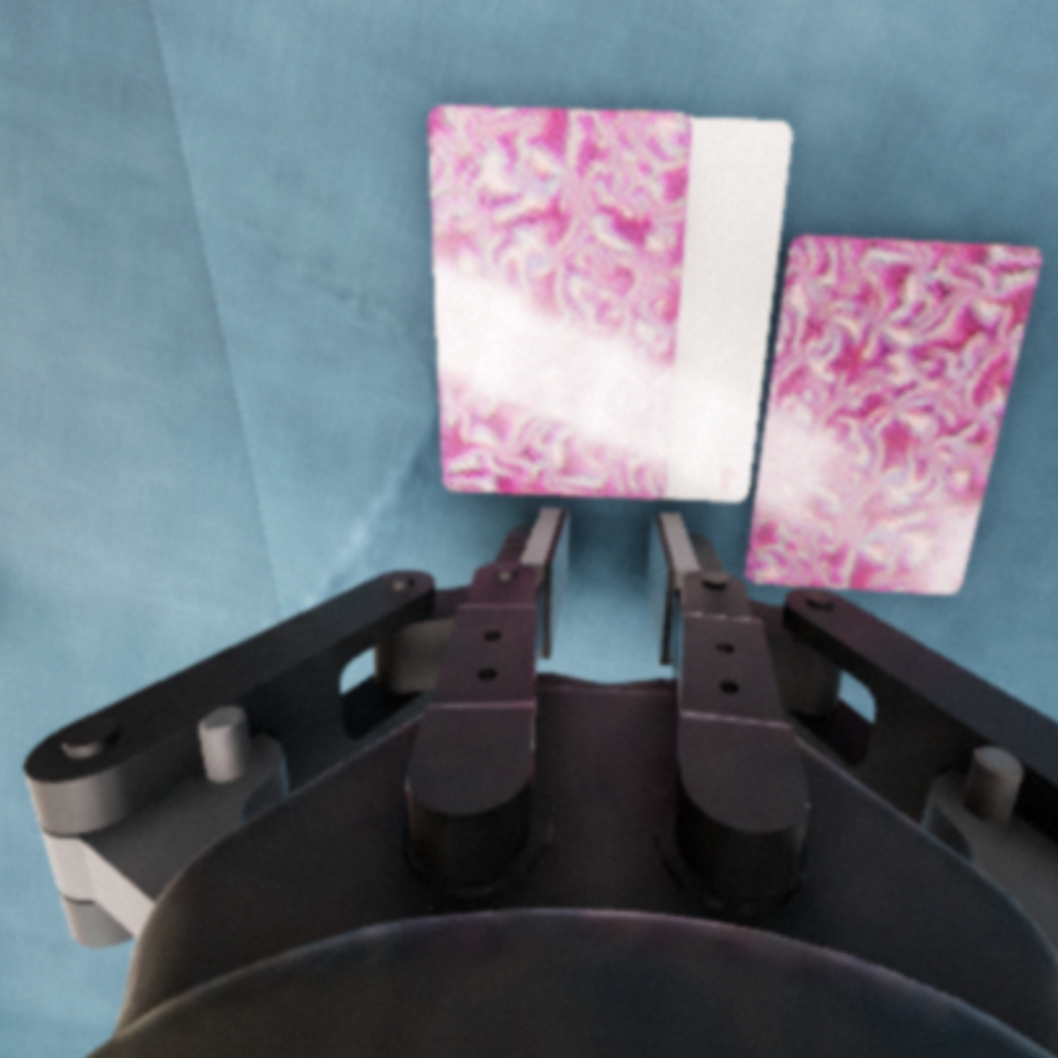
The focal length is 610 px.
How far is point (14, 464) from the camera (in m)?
0.160
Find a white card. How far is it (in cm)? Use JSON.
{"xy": [742, 257], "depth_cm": 13.8}
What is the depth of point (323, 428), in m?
0.155
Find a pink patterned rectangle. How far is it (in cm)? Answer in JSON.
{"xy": [899, 315], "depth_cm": 14.1}
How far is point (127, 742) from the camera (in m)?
0.070
